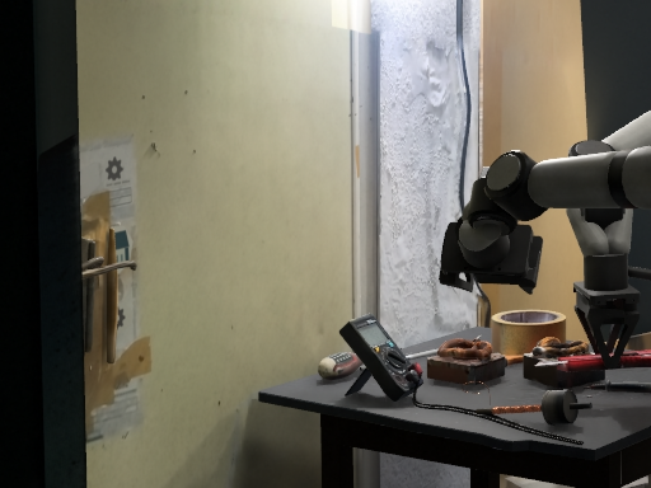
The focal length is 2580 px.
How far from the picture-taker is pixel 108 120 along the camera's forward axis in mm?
3181

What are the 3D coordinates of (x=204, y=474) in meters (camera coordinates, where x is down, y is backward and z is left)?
(0.304, -3.397, 0.160)

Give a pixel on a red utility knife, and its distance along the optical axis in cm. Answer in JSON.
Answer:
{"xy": [562, 365], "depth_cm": 331.9}

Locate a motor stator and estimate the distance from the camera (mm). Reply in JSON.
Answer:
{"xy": [468, 353], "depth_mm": 3449}

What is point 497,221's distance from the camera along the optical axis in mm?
2916

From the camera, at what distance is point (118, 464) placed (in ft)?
10.69

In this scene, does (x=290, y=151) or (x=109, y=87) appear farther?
(x=290, y=151)

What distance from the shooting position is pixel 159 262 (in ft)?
10.77

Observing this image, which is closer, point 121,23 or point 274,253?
point 121,23

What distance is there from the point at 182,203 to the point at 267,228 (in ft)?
0.60

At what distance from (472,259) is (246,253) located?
495 mm

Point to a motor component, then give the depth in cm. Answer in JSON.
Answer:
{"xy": [560, 406], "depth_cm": 321.8}

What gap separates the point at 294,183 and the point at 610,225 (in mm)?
452

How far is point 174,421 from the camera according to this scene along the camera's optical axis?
10.954 feet

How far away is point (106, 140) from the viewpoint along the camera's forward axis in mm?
3181

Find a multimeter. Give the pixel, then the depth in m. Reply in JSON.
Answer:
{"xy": [380, 355], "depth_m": 3.369}

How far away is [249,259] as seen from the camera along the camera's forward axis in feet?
11.25

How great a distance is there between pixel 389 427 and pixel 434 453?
0.07 m

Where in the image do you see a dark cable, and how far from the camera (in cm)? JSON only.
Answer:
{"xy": [464, 137], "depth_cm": 377.1}

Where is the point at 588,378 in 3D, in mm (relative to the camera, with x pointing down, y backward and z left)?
(179, -3438, -350)

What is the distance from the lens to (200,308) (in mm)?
3357
